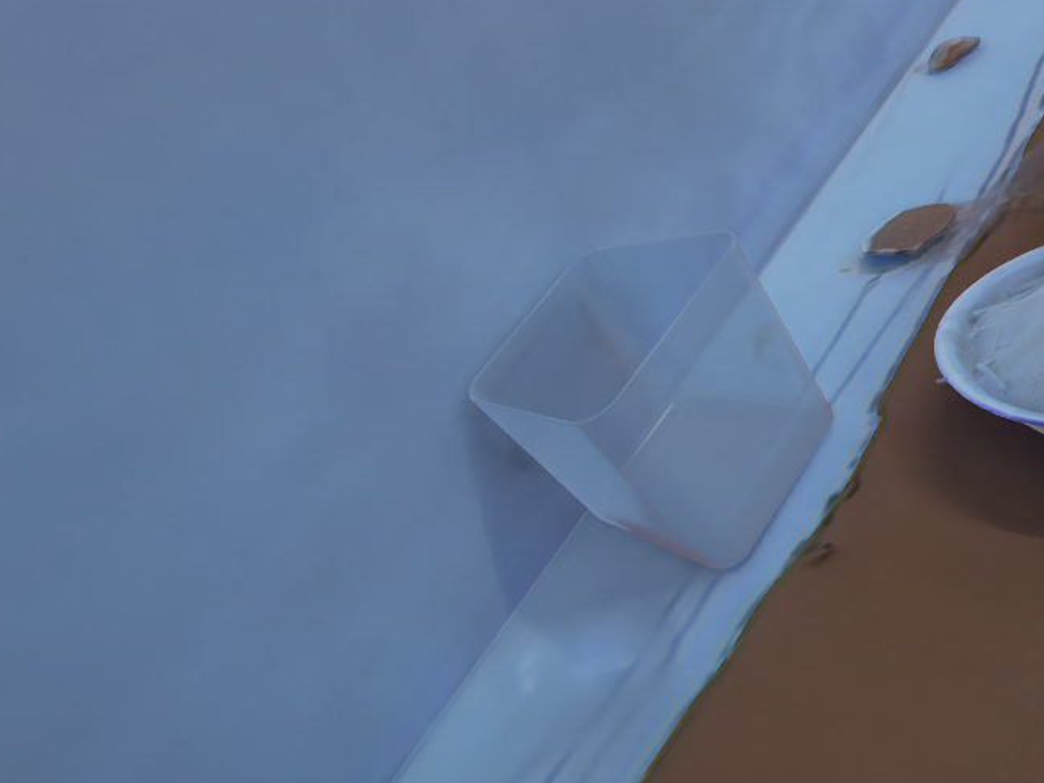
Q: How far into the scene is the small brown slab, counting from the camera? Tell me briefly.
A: The depth of the small brown slab is 435 millimetres.
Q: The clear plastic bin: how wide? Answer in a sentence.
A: The real width of the clear plastic bin is roughly 184 millimetres.
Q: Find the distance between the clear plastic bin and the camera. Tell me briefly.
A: The clear plastic bin sits 453 millimetres from the camera.
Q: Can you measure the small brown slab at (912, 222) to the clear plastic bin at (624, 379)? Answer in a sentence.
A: The real-world distance between the small brown slab at (912, 222) and the clear plastic bin at (624, 379) is approximately 216 millimetres.
